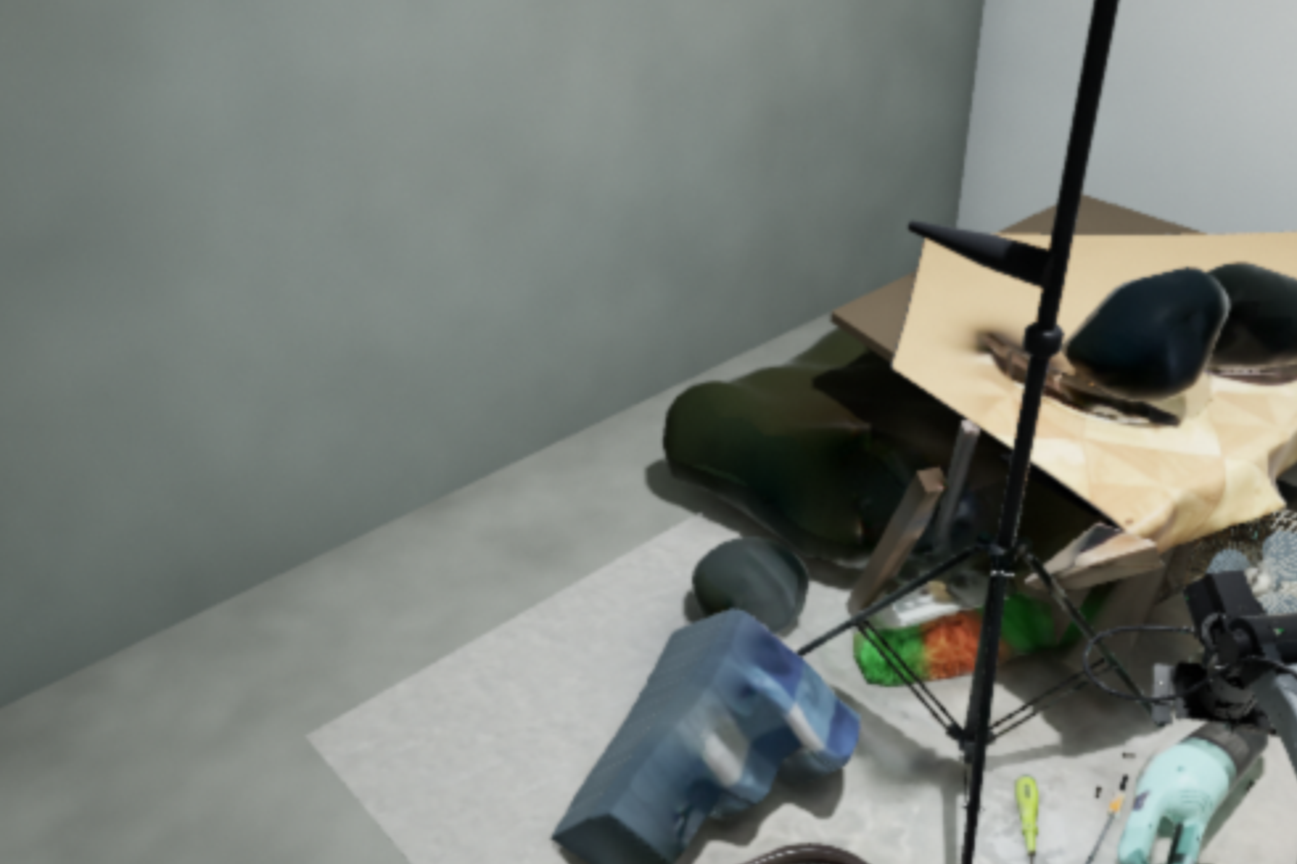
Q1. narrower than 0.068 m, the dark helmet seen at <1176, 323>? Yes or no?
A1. No.

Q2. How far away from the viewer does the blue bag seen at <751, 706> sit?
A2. 1.52 m.

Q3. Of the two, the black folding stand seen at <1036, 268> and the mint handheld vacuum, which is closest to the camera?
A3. The black folding stand.

